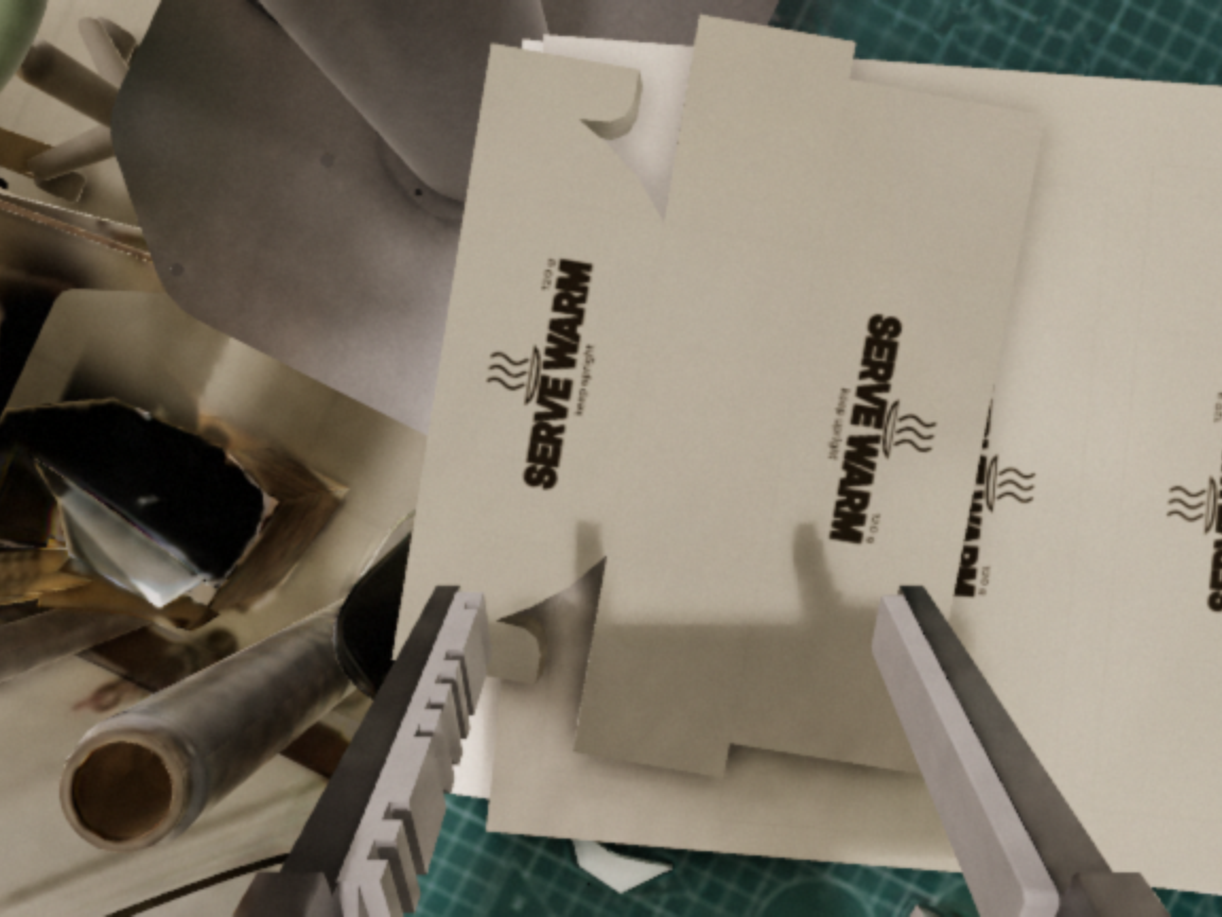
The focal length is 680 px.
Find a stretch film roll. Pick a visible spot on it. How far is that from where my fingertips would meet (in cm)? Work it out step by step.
Where the fingertips would meet: pixel (679, 621), depth ~ 10.2 cm
Stretch film roll: pixel (251, 720), depth ~ 58.3 cm
Ahead = object depth - fingertip depth = 58.3 - 10.2 = 48.1 cm
Right of the fingertips ~ -35.1 cm
Down from the fingertips ~ 20.2 cm
Total distance = sqrt(ahead**2 + right**2 + down**2) = sqrt(48.1**2 + (-35.1)**2 + 20.2**2) = 62.9 cm
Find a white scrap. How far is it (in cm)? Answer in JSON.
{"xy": [590, 856], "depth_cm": 24.9}
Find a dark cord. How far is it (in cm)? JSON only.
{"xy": [153, 901], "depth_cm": 55.3}
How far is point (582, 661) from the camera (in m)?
0.233
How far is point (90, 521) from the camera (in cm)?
79.2
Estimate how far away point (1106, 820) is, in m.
0.235
